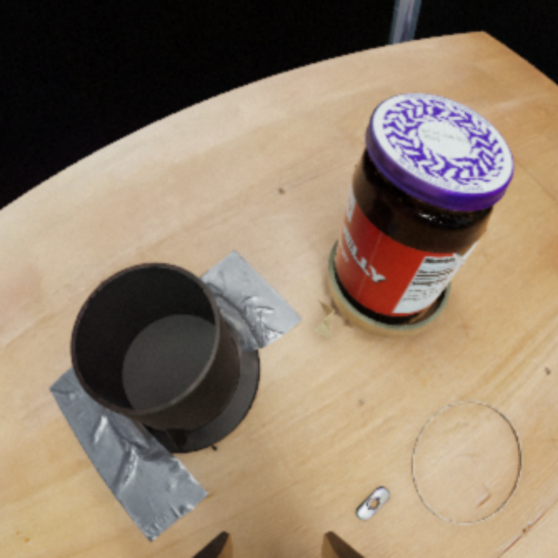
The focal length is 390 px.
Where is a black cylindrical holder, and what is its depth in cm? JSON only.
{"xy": [175, 338], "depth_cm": 24.7}
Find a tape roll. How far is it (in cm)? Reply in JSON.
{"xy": [403, 332], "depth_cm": 23.0}
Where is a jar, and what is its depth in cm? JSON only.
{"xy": [412, 235], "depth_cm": 15.5}
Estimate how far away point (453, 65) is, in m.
0.373
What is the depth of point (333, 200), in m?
0.289
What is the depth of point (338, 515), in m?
0.206
